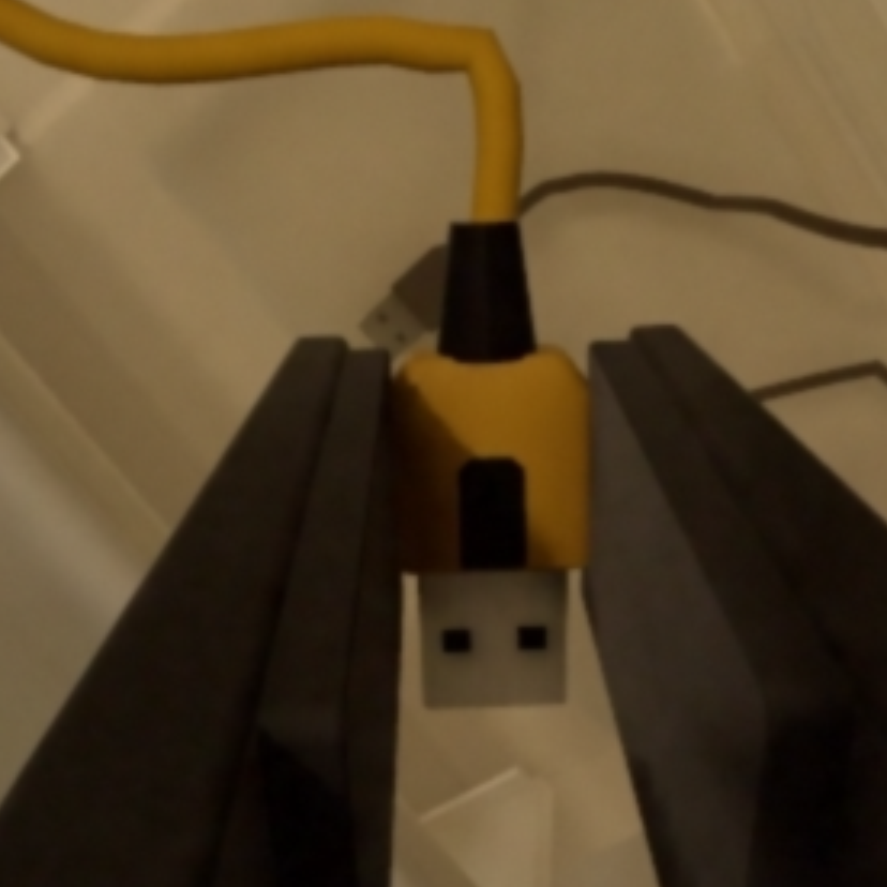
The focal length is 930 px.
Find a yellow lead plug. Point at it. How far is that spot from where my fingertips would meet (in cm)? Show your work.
Where the fingertips would meet: at (490, 476), depth ≈ 7.4 cm
Yellow lead plug: at (502, 570), depth ≈ 7.2 cm
Forward = object depth - fingertip depth = 7.2 - 7.4 = -0.2 cm
Right of the fingertips ≈ 0.1 cm
Down from the fingertips ≈ 0.7 cm
Total distance = √(forward² + right² + down²) = √((-0.2)² + 0.1² + 0.7²) = 0.7 cm
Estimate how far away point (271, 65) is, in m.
0.066
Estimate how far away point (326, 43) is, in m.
0.065
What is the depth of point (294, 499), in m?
0.045
